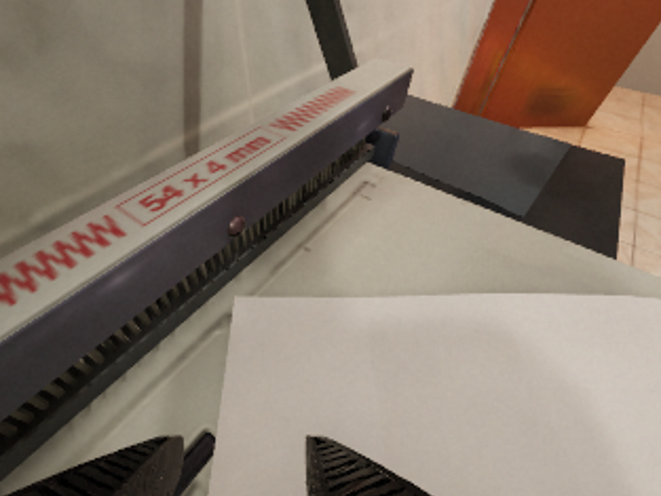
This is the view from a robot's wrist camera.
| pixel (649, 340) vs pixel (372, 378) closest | pixel (372, 378) |
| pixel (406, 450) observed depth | 13.0cm |
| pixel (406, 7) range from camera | 66.4cm |
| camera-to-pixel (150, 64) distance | 26.8cm |
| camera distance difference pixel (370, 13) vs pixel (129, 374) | 42.2cm |
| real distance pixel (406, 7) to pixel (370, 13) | 15.3cm |
